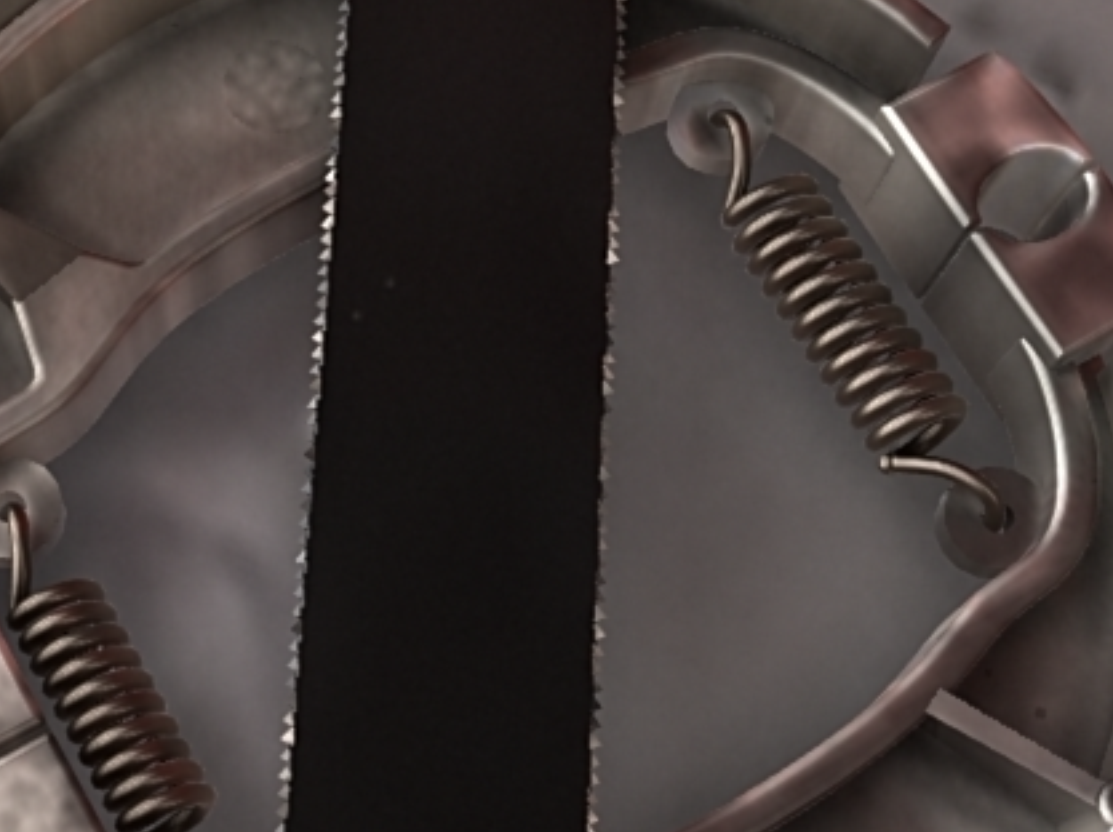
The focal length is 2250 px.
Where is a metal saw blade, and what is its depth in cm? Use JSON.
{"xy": [465, 625], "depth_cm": 17.0}
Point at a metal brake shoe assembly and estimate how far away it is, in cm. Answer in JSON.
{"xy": [1106, 638], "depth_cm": 18.0}
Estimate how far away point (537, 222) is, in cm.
18.0
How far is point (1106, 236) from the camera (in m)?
0.18
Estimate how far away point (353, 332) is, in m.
0.18
